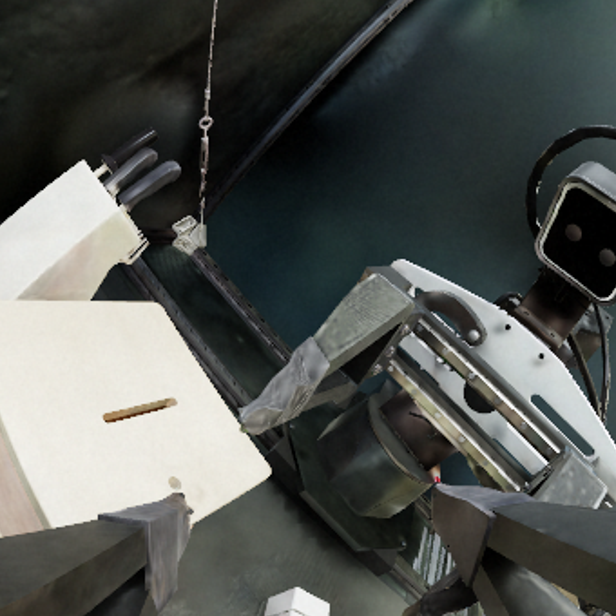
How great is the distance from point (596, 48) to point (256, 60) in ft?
1.623

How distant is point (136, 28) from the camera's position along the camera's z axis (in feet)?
0.951

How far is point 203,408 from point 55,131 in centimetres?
29.6

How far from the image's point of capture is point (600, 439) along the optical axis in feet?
0.455

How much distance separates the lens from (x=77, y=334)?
0.211 m

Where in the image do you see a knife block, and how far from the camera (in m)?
(33, 265), 0.272 m

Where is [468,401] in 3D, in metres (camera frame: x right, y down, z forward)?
(0.075, 0.044, 0.180)

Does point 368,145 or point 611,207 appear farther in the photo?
point 368,145

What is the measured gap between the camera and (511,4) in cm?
44.2

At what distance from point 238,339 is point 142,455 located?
1.265 ft

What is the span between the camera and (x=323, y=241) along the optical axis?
0.598 meters

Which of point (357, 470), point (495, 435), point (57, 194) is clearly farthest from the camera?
point (357, 470)

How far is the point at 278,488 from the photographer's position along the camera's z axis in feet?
1.329

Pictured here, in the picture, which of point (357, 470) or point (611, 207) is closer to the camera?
point (611, 207)

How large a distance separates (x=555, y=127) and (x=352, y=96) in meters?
0.297

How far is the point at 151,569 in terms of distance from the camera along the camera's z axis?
2.77 inches

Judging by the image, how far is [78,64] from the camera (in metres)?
0.277

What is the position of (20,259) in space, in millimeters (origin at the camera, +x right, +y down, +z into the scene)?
(-227, -37, 272)
